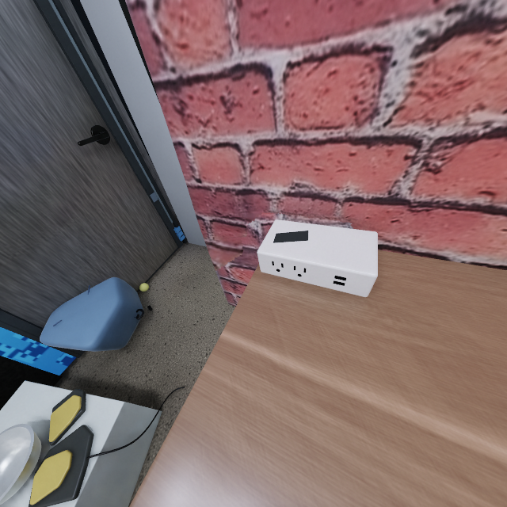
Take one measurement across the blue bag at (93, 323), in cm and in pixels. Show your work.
Physical span ≈ 37.3 cm
Edge pixels: (74, 297), (112, 350)
Span in pixels = √((112 - 74)² + (350 - 297)²) = 65 px
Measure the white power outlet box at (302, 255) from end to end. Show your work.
Physical span ≈ 13.7 cm
Edge pixels: (257, 250), (377, 265)
Span in pixels = √((377 - 257)² + (265 - 250)²) = 121 px
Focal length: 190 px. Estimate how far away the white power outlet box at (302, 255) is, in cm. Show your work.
Depth = focal length · physical span / span in pixels = 190 · 13.7 / 121 = 21.5 cm
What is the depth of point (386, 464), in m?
0.136
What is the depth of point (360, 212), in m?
0.255
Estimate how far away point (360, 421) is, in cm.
15.3
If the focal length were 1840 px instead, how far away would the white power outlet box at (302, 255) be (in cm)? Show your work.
Depth = focal length · physical span / span in pixels = 1840 · 13.7 / 121 = 208.3 cm
